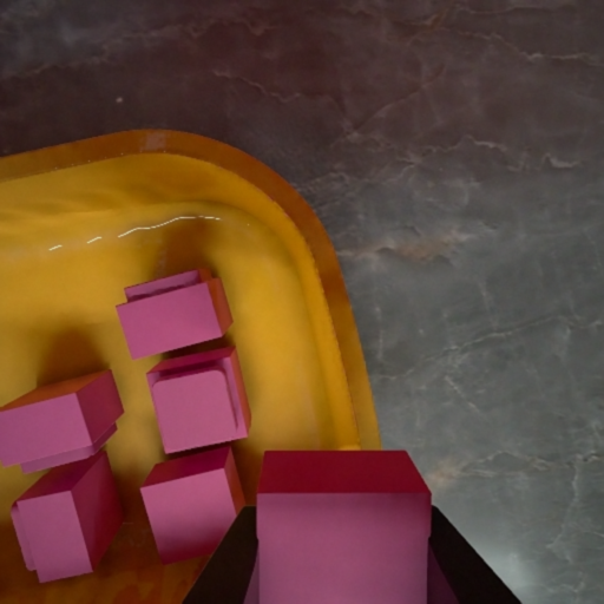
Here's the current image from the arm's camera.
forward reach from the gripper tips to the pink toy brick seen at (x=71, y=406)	5.9 cm.
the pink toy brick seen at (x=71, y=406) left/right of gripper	Left.
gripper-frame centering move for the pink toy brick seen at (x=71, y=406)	Left by 8.4 cm / down by 1.3 cm.
